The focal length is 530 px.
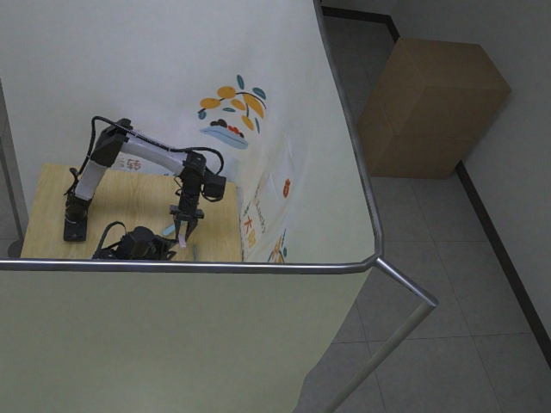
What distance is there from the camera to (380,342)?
260.3 cm

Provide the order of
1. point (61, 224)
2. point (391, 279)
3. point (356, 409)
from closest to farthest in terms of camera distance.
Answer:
1. point (61, 224)
2. point (356, 409)
3. point (391, 279)

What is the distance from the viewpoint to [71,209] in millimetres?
1666

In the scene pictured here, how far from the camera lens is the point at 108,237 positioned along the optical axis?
1.755 meters

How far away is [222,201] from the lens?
196.5 centimetres

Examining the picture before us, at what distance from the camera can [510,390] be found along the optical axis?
8.556 ft

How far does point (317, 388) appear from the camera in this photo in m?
2.380

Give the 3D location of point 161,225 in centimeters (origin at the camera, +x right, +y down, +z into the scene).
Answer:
(-39.7, 6.7, 183.5)

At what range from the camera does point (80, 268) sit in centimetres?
66.8

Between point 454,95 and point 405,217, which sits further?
point 405,217

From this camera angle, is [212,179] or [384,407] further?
[384,407]

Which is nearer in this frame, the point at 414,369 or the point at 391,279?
the point at 414,369

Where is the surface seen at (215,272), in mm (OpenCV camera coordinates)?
(-81, 89, 714)

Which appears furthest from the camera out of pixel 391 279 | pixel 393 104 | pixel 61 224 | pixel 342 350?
pixel 393 104

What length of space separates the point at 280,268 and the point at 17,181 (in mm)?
2376

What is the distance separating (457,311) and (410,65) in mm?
1361

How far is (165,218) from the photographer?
185.9cm

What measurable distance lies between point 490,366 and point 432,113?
1378mm

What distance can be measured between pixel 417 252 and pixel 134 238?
2066 mm

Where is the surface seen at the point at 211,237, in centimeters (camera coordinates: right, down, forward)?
(-22.6, 10.8, 185.5)

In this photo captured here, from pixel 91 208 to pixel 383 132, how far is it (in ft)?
6.244

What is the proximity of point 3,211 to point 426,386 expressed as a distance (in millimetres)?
2213

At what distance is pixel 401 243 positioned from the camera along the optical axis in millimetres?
3044
